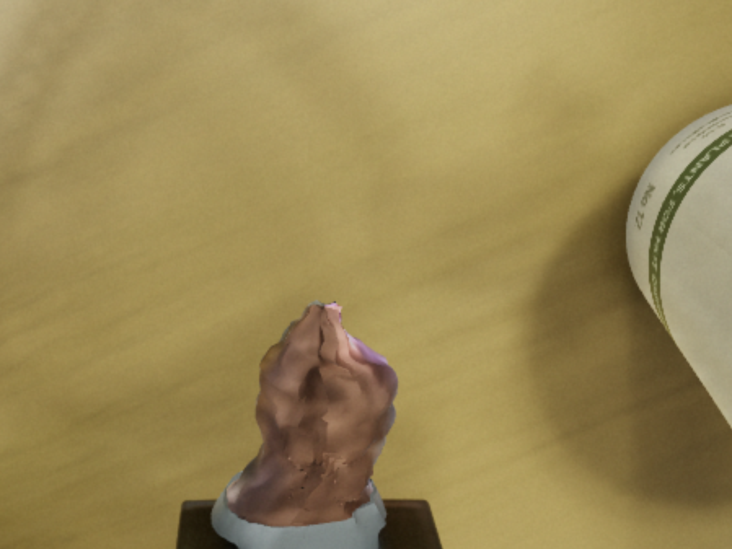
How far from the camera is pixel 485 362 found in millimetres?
297

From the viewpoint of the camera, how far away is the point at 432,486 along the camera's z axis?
306 mm

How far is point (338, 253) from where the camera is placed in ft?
0.93

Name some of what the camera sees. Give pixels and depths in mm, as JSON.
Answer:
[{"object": "candy", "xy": [318, 510], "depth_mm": 132}]

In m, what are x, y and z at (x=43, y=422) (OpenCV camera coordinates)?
(-0.080, 0.037, 0.286)

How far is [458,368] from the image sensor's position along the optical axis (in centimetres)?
29.6

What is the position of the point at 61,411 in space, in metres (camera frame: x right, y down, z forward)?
(-0.075, 0.034, 0.286)

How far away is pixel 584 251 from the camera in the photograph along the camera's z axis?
0.955 feet

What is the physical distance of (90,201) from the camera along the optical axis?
271mm

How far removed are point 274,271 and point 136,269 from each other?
33mm

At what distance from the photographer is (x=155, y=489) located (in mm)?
296

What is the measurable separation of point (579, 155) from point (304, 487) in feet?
0.56

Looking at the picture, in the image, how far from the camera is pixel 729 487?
0.32 meters
